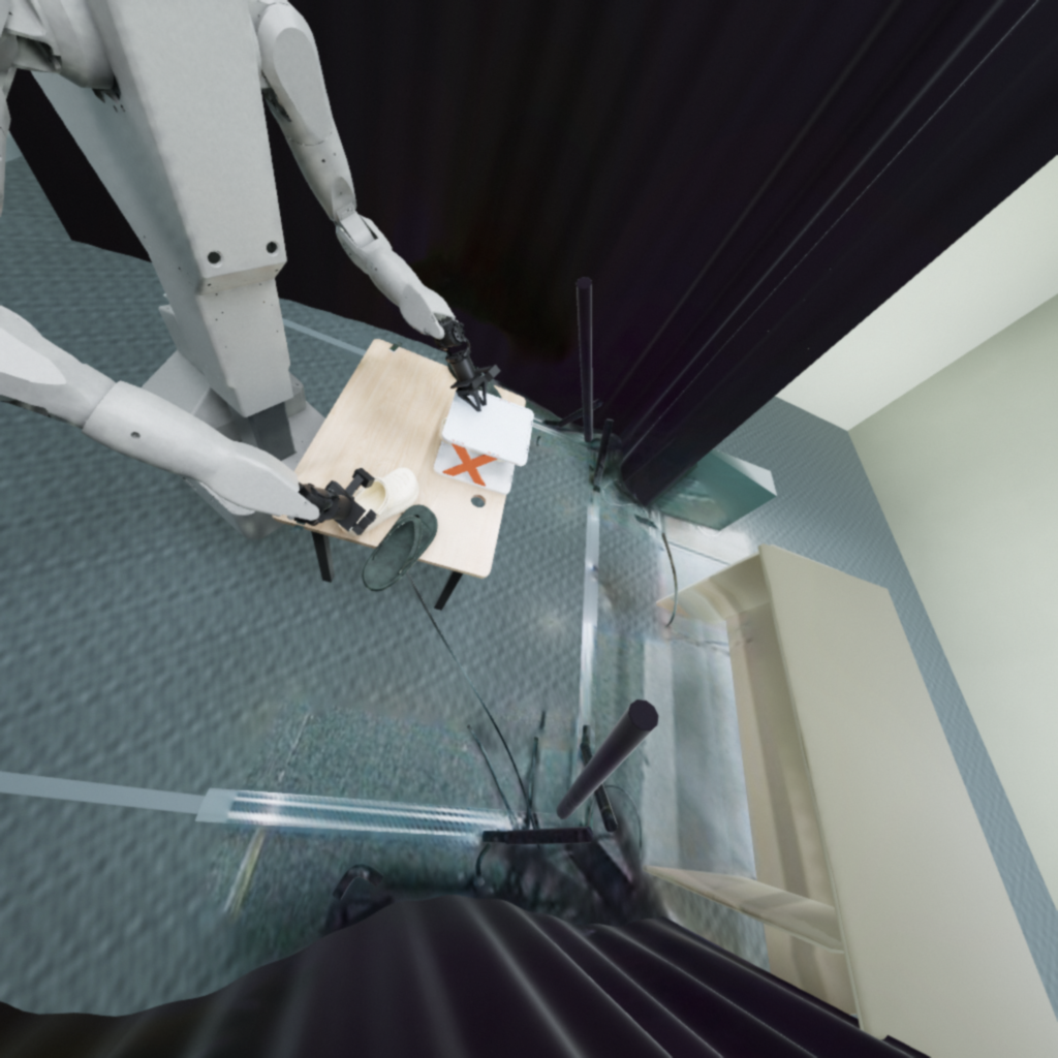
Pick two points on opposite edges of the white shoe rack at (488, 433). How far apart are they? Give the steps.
Actual size ≈ 29.5 cm
Edge pixels: (472, 485), (499, 397)
Size in pixels = √((499 - 472)² + (485 - 397)²) = 92 px
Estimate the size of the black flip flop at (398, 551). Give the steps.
Actual size ≈ 28.6 cm
Edge pixels: (370, 589), (430, 510)
Size in pixels = √((430 - 370)² + (589 - 510)²) = 99 px
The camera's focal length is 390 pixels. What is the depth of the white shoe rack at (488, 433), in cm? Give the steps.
Depth = focal length × actual size / size in pixels = 390 × 29.5 / 92 = 125.1 cm
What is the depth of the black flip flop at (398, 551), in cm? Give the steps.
Depth = focal length × actual size / size in pixels = 390 × 28.6 / 99 = 112.7 cm
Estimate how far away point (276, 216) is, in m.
0.795
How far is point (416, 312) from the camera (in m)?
1.029
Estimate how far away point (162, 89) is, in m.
0.565
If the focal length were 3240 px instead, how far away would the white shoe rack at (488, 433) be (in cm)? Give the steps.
Depth = focal length × actual size / size in pixels = 3240 × 29.5 / 92 = 1038.9 cm
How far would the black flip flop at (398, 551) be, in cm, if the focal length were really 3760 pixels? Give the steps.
Depth = focal length × actual size / size in pixels = 3760 × 28.6 / 99 = 1086.2 cm
